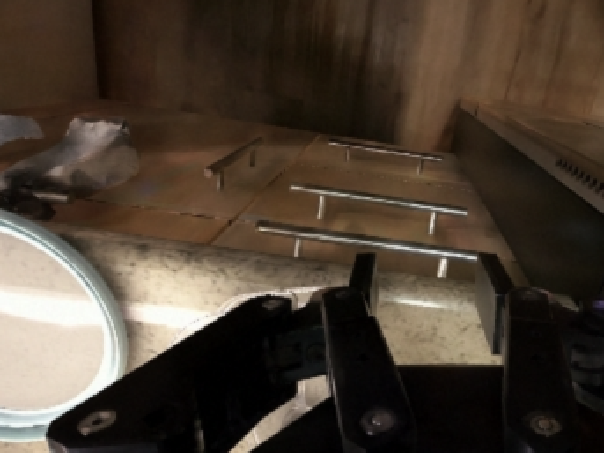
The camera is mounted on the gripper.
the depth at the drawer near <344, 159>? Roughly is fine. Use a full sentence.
The camera is separated from the drawer near <344, 159> by 81 centimetres.
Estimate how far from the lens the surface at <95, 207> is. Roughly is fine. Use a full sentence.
The surface at <95, 207> lies at roughly 51 centimetres from the camera.
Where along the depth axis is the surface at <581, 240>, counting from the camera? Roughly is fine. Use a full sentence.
The distance from the camera to the surface at <581, 240> is 30 centimetres.
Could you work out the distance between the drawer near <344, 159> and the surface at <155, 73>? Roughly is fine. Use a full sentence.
The drawer near <344, 159> and the surface at <155, 73> sit about 61 centimetres from each other.
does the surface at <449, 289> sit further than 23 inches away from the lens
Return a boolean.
False
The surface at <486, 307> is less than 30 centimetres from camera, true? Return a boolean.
True
